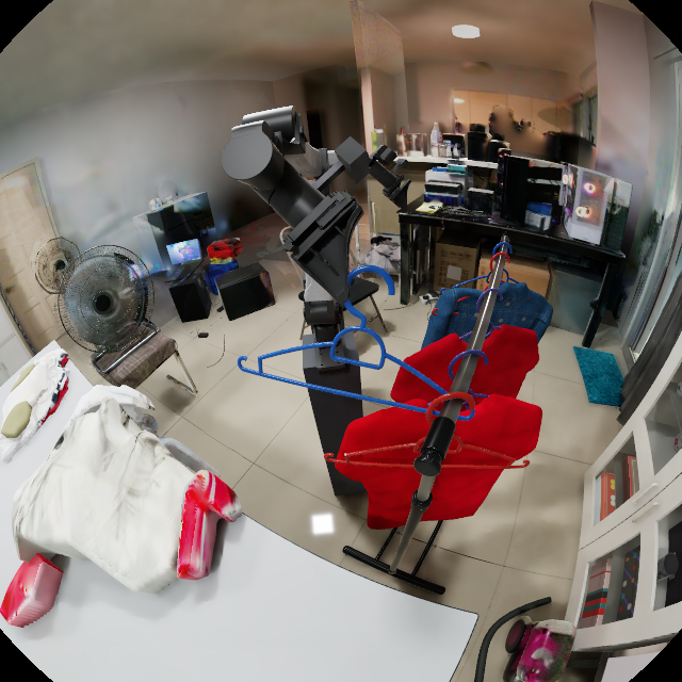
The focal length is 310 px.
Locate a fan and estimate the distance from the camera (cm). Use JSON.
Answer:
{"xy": [114, 301], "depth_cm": 129.8}

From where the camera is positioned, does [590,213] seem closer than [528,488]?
No

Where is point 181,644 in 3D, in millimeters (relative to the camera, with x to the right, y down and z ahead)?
(-238, 453, 252)

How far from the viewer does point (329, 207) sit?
32.1 cm

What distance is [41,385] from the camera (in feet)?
2.108

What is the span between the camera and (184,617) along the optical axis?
0.953 feet

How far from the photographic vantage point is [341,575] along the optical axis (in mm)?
359

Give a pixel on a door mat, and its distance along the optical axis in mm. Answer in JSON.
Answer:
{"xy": [606, 387], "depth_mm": 1388}

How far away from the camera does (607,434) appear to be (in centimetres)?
117.2

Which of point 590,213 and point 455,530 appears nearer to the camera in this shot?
point 455,530

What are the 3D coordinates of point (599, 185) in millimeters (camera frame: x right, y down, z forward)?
(1474, -884, 1152)

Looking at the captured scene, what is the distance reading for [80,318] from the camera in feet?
3.802

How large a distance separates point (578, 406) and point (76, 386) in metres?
2.326

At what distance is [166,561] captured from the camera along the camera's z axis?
32.3 cm

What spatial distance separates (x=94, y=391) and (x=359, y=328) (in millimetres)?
561

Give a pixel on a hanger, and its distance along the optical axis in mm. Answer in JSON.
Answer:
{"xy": [292, 382], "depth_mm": 432}

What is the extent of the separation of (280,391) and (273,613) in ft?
4.727

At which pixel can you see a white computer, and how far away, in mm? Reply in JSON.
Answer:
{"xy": [590, 203], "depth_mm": 1240}

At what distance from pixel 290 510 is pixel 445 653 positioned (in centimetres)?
101.8

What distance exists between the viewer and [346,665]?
0.244 meters

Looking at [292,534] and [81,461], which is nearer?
[81,461]

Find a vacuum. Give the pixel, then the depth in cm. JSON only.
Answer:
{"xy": [523, 632], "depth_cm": 52.6}
